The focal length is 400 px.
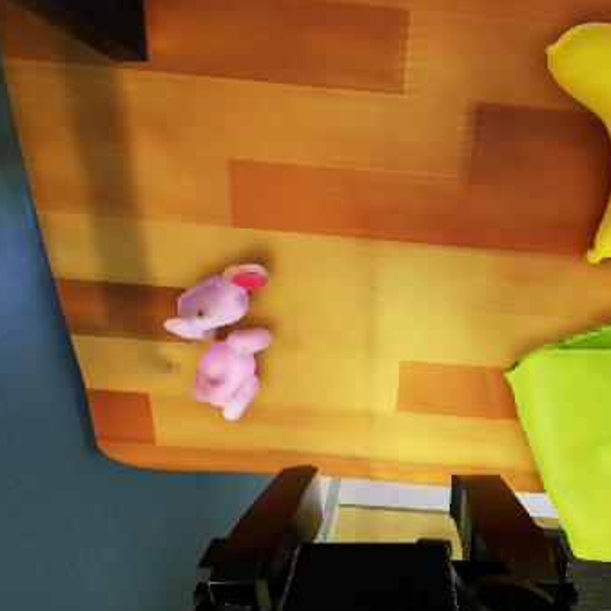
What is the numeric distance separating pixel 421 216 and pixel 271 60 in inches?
3.39

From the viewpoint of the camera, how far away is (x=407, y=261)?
0.186 m

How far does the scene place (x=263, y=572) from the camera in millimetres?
99

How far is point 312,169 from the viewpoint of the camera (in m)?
0.186

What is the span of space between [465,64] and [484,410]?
0.523 feet

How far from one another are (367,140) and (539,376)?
0.438 ft

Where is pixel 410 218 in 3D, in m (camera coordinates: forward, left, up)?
(0.181, -0.050, 0.039)

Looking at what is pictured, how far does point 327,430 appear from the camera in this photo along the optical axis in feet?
0.715

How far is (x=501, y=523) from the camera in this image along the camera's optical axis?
0.099m

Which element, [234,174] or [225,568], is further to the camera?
[234,174]

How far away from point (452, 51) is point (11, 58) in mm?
178

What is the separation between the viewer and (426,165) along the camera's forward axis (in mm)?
174

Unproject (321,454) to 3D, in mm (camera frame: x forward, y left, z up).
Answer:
(222, -12, -84)

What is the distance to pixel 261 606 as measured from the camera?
3.92 inches

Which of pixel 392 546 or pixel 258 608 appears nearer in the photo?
pixel 392 546

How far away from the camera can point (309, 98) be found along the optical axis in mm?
180

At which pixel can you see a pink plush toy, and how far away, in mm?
[231,370], 197 mm
